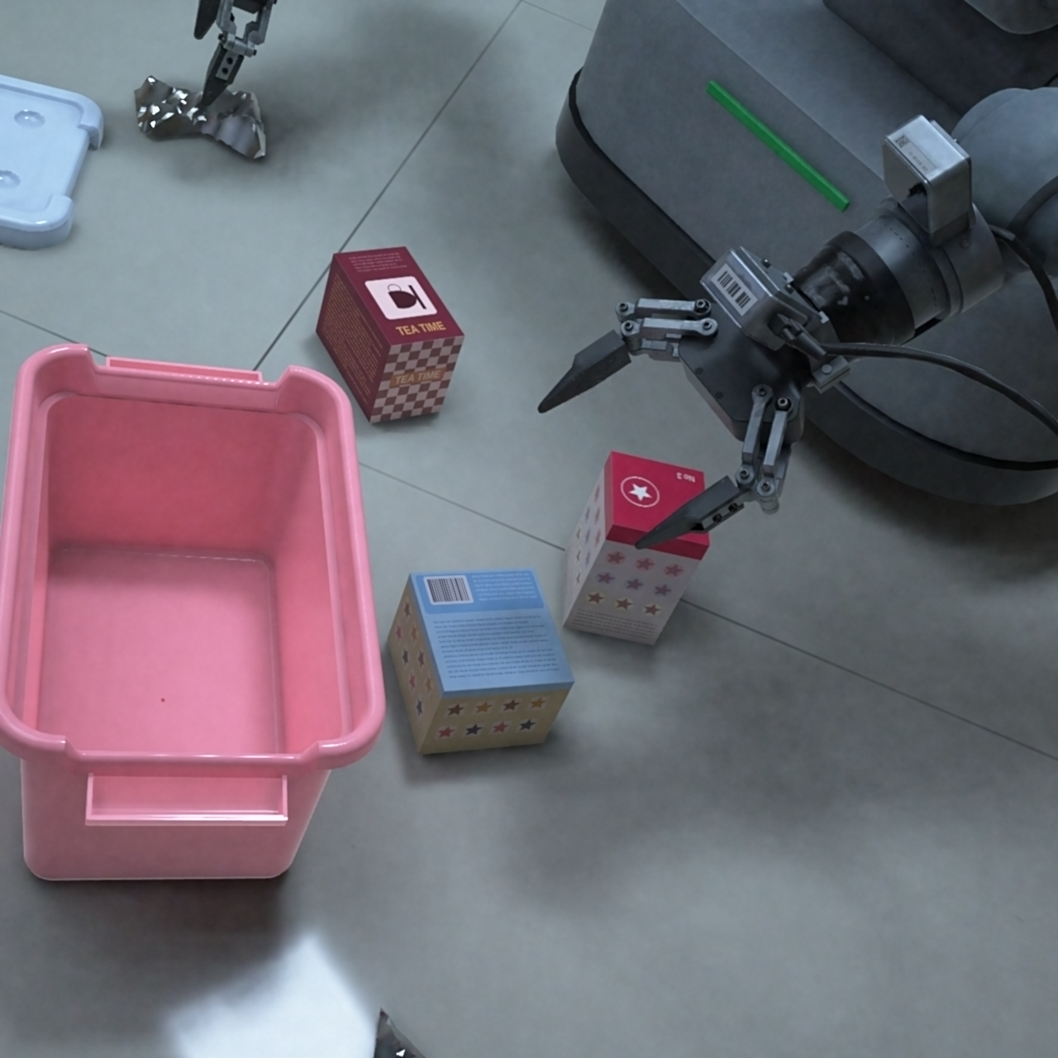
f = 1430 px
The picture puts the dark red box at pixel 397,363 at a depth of 1.04 m.
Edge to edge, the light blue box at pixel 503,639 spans 0.11 m.
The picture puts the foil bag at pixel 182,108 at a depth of 1.26 m.
